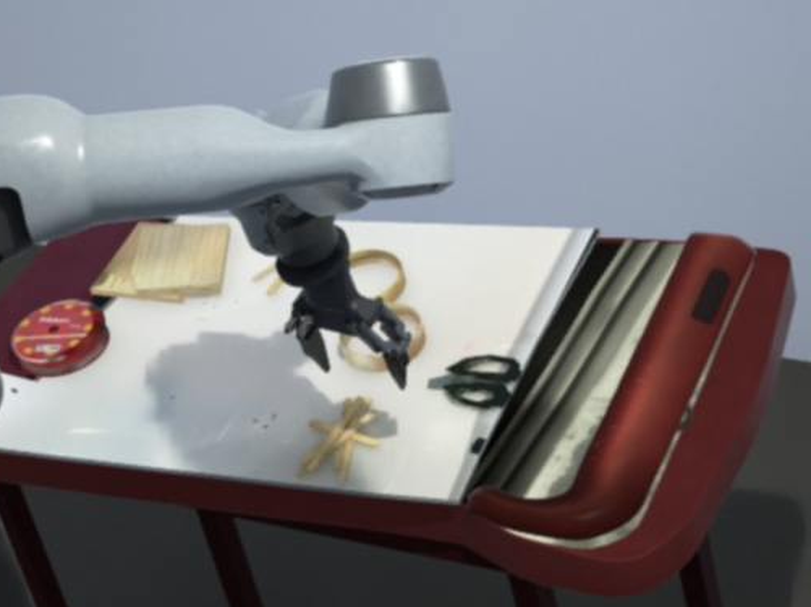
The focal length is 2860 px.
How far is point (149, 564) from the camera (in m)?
3.958
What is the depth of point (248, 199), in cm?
233.0
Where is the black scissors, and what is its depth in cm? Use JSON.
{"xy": [457, 376], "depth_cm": 298.7}
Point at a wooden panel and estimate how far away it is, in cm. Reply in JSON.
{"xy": [190, 264], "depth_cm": 323.2}
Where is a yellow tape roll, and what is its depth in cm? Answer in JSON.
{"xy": [397, 287], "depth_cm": 311.6}
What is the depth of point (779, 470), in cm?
380.6
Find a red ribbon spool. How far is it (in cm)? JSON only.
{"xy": [70, 340], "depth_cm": 316.2}
